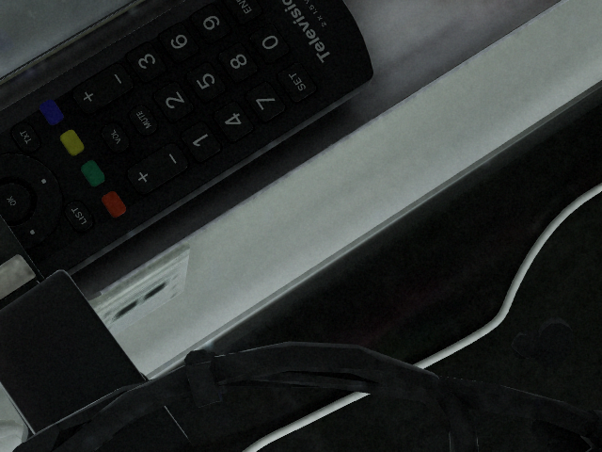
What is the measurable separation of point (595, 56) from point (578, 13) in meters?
0.212

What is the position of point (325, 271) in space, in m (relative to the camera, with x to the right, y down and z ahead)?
(0.021, 0.038, 1.401)

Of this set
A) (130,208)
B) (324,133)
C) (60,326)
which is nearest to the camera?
(60,326)

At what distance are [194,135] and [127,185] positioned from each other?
24 mm

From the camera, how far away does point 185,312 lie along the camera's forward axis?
1.181 m

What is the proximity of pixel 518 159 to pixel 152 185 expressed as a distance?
3.471 feet

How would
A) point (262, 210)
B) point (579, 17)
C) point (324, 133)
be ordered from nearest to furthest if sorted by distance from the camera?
point (324, 133), point (262, 210), point (579, 17)

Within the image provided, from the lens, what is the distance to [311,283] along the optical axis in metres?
1.414

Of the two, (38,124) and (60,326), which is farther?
(38,124)

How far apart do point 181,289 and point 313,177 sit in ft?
0.352

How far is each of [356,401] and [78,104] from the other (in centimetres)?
98.0

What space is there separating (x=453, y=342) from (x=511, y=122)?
225 mm

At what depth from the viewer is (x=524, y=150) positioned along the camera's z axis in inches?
58.65

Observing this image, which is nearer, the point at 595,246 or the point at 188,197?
the point at 188,197

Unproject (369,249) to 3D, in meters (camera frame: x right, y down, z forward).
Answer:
(0.058, 0.020, 1.441)

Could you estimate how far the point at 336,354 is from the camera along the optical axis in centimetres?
31.0

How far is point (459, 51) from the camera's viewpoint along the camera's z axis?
52.2 cm

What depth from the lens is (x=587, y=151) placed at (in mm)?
1516

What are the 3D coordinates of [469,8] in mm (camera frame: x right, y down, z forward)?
(53, -68, 532)

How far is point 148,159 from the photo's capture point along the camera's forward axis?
1.570 ft

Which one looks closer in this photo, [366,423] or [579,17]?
[579,17]

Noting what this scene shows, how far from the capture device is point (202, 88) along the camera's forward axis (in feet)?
1.594

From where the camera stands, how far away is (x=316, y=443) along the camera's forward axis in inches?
56.11
